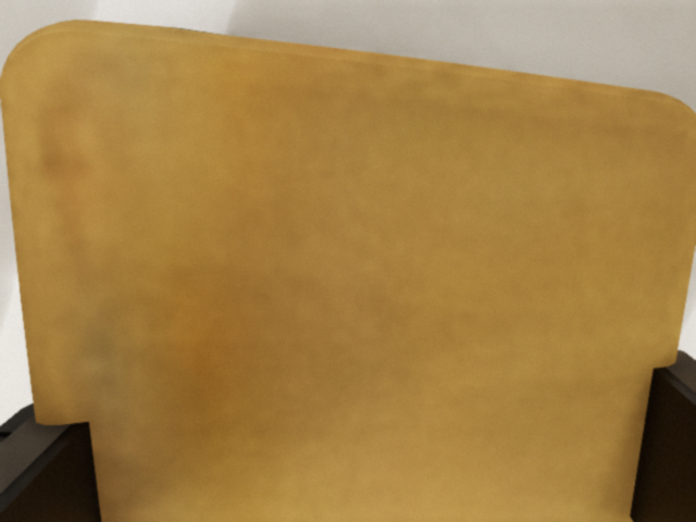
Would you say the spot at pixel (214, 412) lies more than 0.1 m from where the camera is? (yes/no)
no
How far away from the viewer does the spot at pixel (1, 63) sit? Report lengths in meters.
0.107 m
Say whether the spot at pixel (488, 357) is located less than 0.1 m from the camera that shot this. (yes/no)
yes
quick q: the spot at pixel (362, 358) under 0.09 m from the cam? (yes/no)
yes
